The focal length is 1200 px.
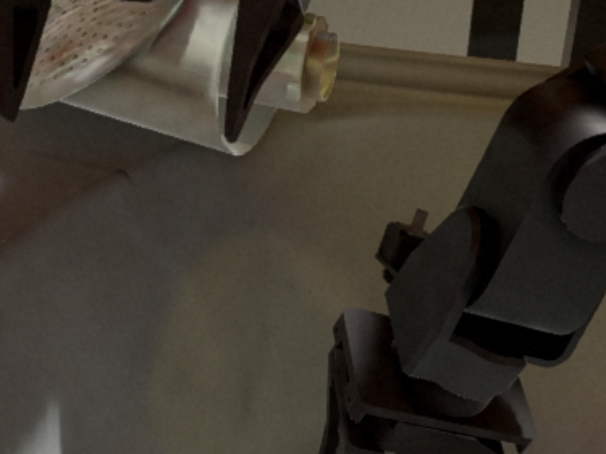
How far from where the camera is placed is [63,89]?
646 mm

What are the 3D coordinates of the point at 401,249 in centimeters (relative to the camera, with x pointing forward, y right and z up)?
(66.5, 5.5, -1.2)

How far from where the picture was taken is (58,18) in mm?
702

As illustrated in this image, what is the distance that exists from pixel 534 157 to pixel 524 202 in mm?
20

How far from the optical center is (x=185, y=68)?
63.4cm

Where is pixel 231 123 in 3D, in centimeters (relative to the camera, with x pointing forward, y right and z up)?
(52.7, -3.1, 4.5)

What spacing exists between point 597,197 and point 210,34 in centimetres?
23.4

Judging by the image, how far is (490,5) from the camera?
1.067m

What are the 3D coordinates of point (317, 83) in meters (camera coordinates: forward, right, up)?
(0.662, 0.008, 0.080)

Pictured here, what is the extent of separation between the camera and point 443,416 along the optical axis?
590 millimetres

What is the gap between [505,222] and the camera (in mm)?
533

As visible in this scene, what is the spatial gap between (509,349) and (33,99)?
0.291m

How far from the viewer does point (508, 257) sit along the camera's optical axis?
1.733 feet

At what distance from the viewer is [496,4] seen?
3.493ft

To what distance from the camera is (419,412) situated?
58.5cm
